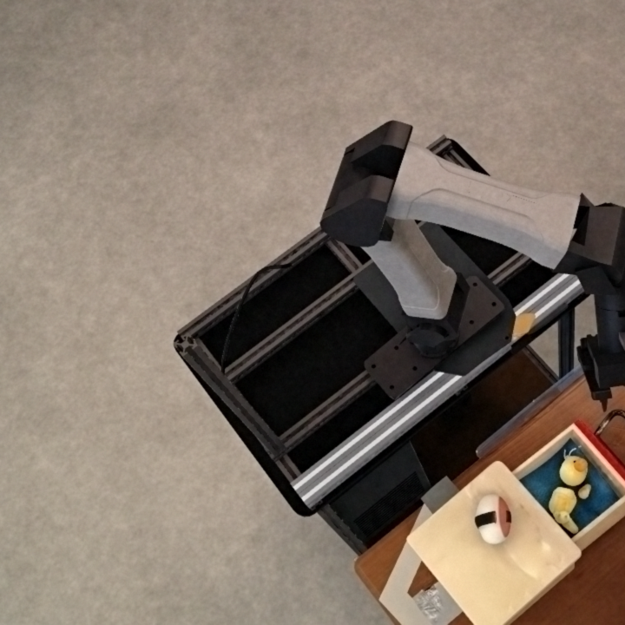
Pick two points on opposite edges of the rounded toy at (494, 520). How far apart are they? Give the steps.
True size ≈ 5.4 cm
Opposite edges: (482, 497), (504, 540)
Size in pixels = √((504 − 482)² + (540 − 497)²) = 48 px
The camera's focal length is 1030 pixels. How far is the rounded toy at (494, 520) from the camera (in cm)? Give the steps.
Depth = focal length × true size / size in pixels = 1030 × 5.4 / 48 = 115.9 cm
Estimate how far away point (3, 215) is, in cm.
242.0
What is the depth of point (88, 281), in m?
2.319
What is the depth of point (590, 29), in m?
2.431
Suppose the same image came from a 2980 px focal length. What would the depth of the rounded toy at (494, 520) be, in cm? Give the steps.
Depth = focal length × true size / size in pixels = 2980 × 5.4 / 48 = 335.3 cm
